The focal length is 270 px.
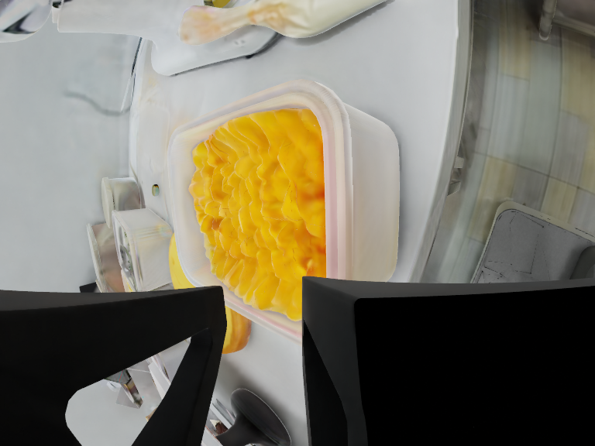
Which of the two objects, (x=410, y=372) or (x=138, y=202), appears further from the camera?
(x=138, y=202)

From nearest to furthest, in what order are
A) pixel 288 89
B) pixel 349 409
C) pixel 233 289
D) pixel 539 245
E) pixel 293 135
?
1. pixel 349 409
2. pixel 288 89
3. pixel 293 135
4. pixel 233 289
5. pixel 539 245

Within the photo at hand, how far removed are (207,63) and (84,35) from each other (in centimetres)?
59.8

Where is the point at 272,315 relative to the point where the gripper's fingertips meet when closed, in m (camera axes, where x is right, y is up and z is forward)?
(-0.008, -0.042, 0.107)

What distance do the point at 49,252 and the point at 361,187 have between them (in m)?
0.963

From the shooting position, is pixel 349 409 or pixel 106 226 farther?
pixel 106 226

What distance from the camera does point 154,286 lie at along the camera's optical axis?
52.9 centimetres

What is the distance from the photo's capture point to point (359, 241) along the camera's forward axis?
0.148m

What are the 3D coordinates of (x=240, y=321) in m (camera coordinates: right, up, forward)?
(-0.082, -0.143, 0.370)

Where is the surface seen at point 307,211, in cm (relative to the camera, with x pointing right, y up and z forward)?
(0.6, 0.7, 15.7)

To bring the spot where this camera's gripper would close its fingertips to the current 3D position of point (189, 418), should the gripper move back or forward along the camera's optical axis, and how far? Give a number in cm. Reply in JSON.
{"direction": "back", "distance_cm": 3.3}

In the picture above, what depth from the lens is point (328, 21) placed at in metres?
0.188

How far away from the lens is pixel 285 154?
0.159 m

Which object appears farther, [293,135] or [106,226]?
[106,226]

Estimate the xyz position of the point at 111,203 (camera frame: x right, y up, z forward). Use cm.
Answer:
(-50.7, 5.4, 61.8)

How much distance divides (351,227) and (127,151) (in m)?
0.868

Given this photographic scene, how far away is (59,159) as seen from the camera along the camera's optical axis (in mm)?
570

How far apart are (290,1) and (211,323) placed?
0.827 ft

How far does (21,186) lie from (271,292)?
0.857 meters

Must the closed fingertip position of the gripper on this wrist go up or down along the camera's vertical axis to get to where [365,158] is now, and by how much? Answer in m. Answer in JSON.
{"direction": "up", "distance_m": 0.059}

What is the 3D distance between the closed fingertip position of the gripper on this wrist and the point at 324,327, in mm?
51

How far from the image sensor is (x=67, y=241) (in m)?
0.657

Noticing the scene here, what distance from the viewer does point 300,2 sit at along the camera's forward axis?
18.1 centimetres

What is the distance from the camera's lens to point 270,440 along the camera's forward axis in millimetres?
395

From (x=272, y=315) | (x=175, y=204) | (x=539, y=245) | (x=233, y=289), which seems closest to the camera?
(x=272, y=315)

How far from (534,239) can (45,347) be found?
2.669ft

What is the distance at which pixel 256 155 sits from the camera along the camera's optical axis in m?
0.186
